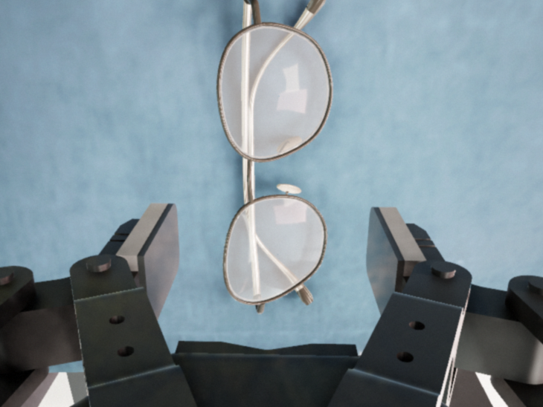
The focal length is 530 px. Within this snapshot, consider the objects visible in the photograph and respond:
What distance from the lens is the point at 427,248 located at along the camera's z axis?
136mm

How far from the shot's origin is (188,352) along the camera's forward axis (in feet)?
0.295

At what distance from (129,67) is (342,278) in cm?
13.8

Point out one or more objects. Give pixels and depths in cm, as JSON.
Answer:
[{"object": "eyeglasses", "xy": [245, 85], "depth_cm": 20.3}]

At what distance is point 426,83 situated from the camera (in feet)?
0.737

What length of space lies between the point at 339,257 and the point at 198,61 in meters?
0.111

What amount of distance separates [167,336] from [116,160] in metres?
0.095

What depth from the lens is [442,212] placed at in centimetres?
24.5

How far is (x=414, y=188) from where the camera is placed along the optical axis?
0.241m

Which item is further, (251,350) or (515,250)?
(515,250)

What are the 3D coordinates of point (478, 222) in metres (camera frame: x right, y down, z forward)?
(0.097, 0.009, 0.246)

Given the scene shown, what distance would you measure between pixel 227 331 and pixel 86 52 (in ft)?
0.487

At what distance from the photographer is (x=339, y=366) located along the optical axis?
8.5cm

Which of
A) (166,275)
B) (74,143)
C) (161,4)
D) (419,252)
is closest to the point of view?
(419,252)

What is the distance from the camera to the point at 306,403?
77 mm

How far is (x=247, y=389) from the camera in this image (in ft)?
0.263

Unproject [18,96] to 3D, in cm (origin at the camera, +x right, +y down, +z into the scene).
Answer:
(-11.0, -4.6, 23.0)

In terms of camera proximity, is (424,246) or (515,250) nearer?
(424,246)
